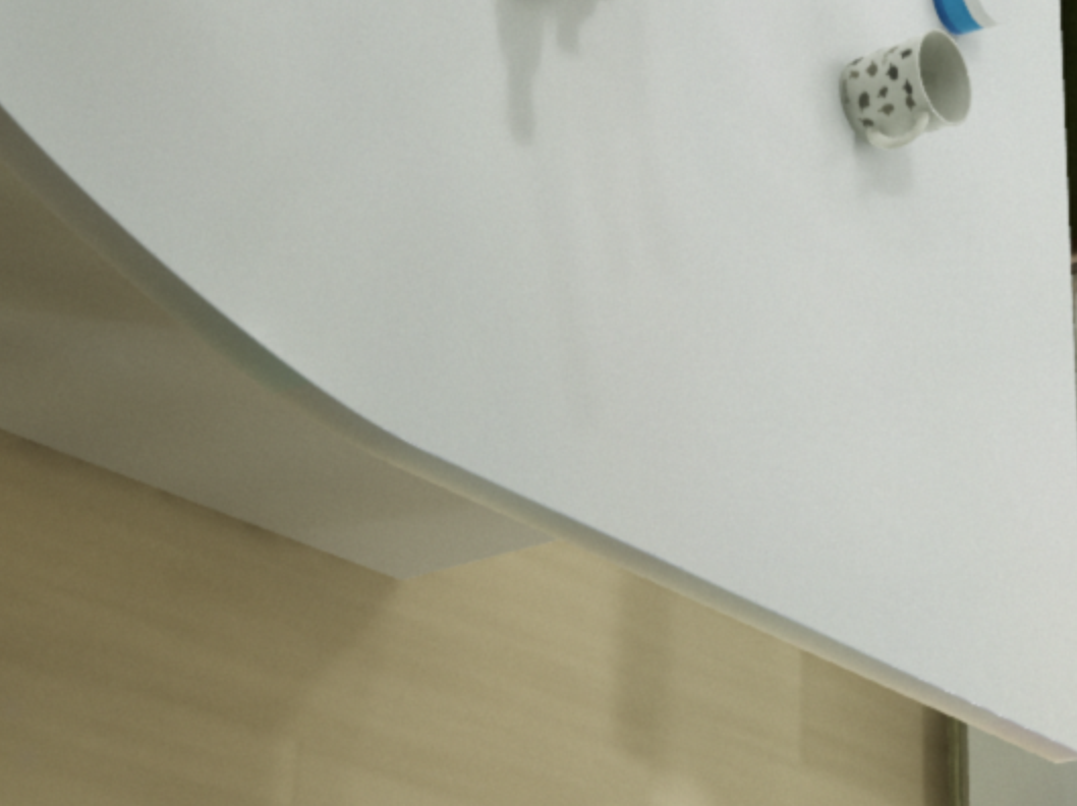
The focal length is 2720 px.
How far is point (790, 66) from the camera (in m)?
2.535
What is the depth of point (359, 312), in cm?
196.3
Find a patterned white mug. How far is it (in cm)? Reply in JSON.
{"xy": [900, 94], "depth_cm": 255.4}
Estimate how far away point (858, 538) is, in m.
2.424
